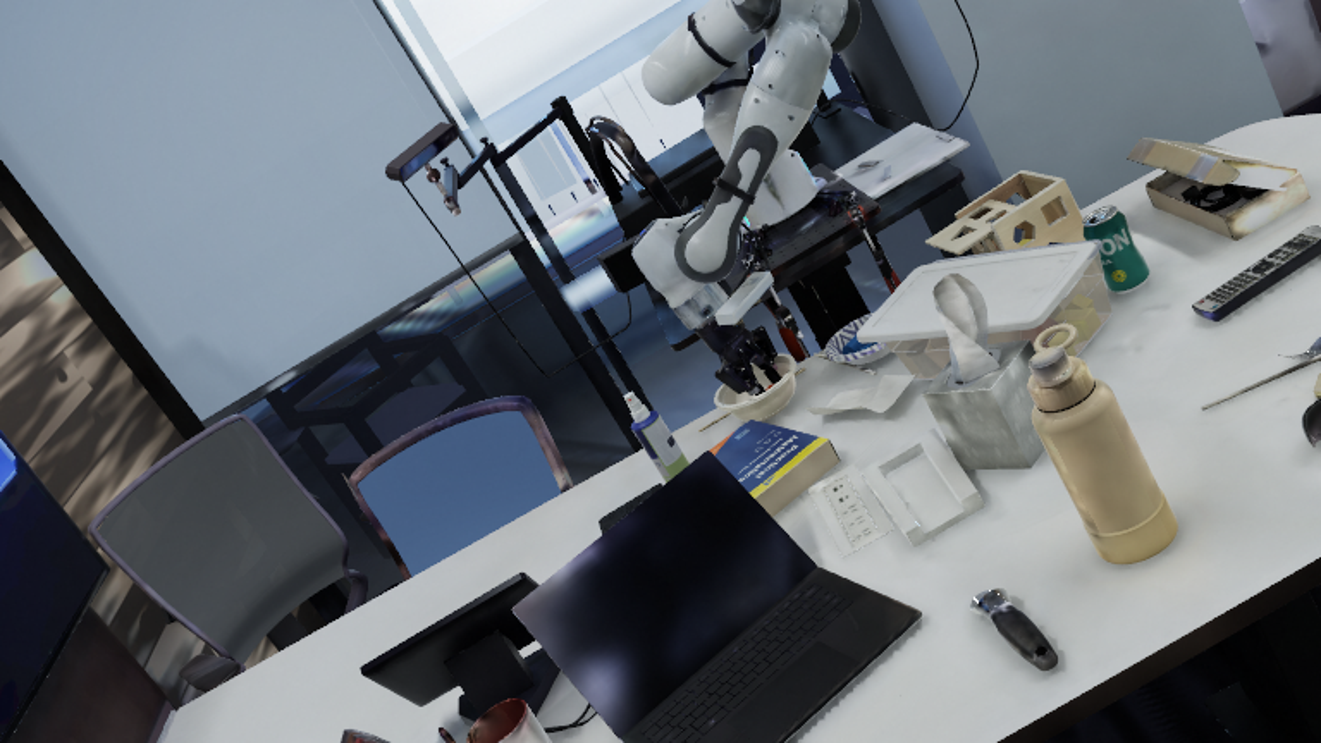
1. Would you mind estimating how wide the beige water bottle at (x=1094, y=430) is?
Options: 0.05 m | 0.09 m | 0.15 m
0.09 m
2. Now find how far the wooden shape sorter box at (x=1048, y=198) is from the laptop at (x=661, y=637).
Options: 1.45 m | 0.95 m
0.95 m
3. Which is the far one, the beige water bottle at (x=1094, y=430) or the wooden shape sorter box at (x=1048, y=198)?
Options: the beige water bottle | the wooden shape sorter box
the wooden shape sorter box
